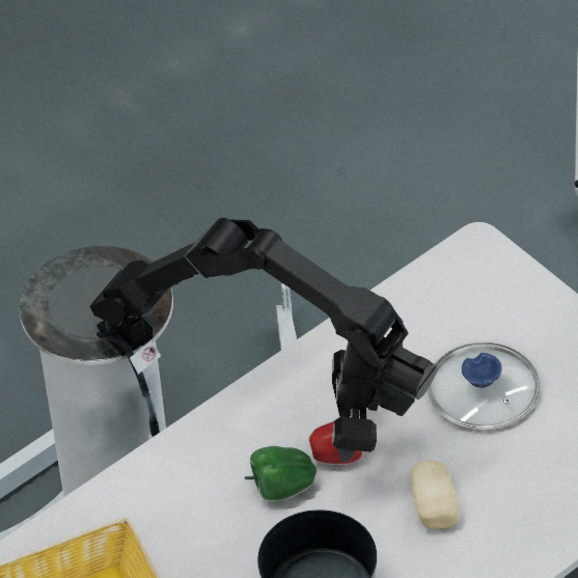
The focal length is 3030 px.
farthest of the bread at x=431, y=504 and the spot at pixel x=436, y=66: The spot at pixel x=436, y=66
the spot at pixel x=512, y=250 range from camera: 477 centimetres
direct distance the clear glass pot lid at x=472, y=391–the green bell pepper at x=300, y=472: 31 centimetres
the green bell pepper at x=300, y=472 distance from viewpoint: 444 centimetres
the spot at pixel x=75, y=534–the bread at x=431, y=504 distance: 52 centimetres
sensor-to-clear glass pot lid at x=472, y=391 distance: 456 centimetres
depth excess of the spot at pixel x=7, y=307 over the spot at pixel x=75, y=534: 139 centimetres
